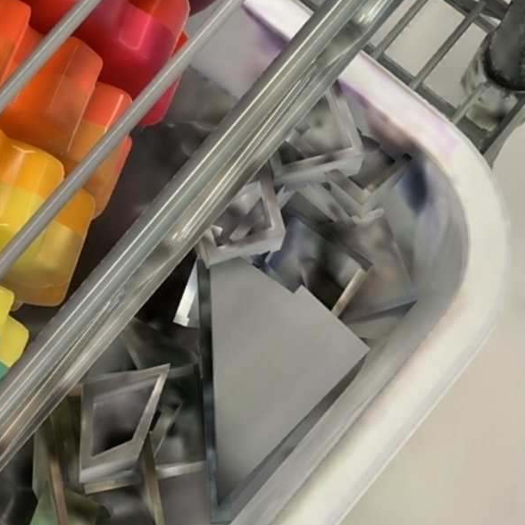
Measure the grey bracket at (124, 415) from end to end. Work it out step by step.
Real span ≈ 3.4 cm
Edge pixels: (123, 471), (125, 374)
Apparent span = √((125 - 123)² + (471 - 374)²) = 97 px
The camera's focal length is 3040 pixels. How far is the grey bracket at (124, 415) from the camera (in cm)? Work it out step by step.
Depth = focal length · real span / apparent span = 3040 · 3.4 / 97 = 106.6 cm
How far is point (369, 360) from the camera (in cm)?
116.8
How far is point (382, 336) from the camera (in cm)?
110.1
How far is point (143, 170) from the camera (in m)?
1.123
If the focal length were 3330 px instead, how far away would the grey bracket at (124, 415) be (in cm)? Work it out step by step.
Depth = focal length · real span / apparent span = 3330 · 3.4 / 97 = 116.7 cm
